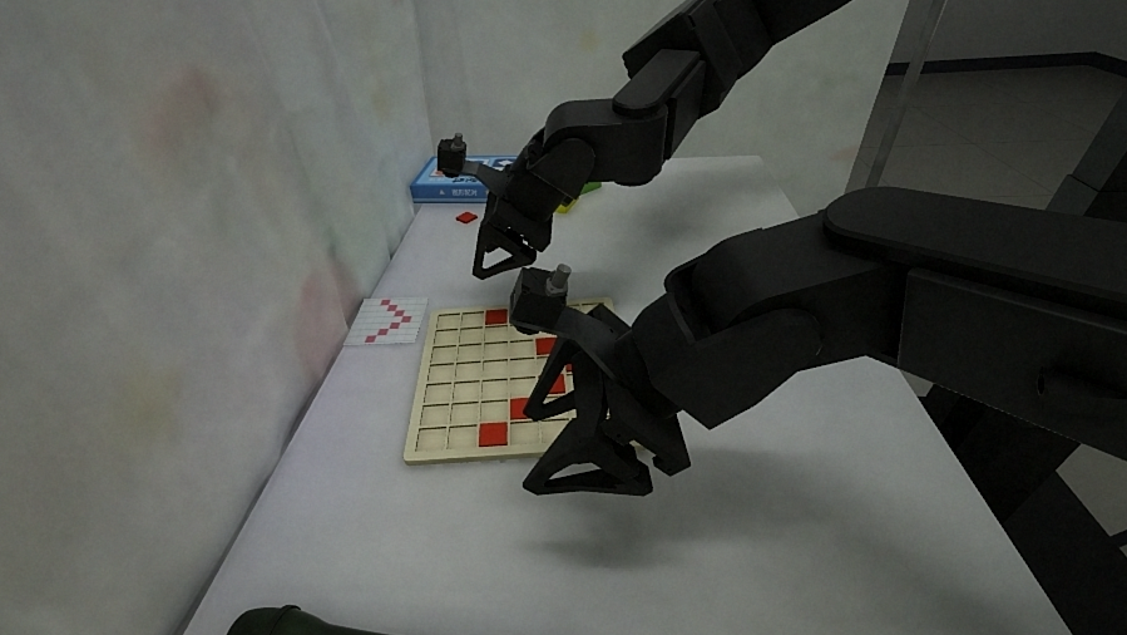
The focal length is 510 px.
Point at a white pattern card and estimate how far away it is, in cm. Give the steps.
Position in the image: (375, 324)
Edges: (353, 322), (422, 319)
Apparent span = sqrt((422 - 353)**2 + (322 - 319)**2) = 69 px
Physical span ~ 8.7 cm
Distance from the camera = focal length * physical span / apparent span = 510 * 8.7 / 69 = 64.3 cm
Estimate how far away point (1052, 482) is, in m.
0.935
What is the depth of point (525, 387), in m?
0.527
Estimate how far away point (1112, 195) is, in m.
0.534
